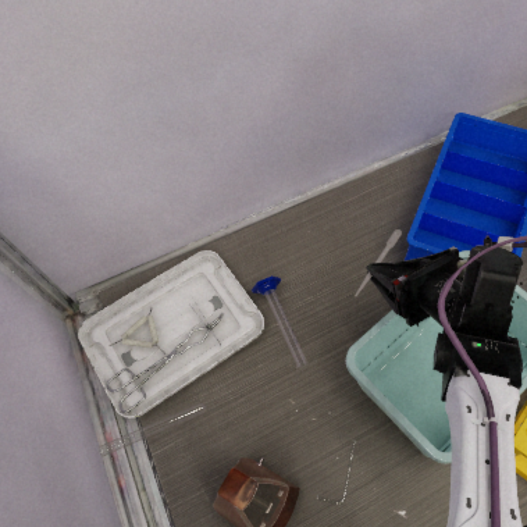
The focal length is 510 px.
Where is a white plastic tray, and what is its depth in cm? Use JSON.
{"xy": [232, 335], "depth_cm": 93.1}
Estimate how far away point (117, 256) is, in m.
1.001
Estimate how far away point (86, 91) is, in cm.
69.8
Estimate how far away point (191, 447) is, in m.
0.851
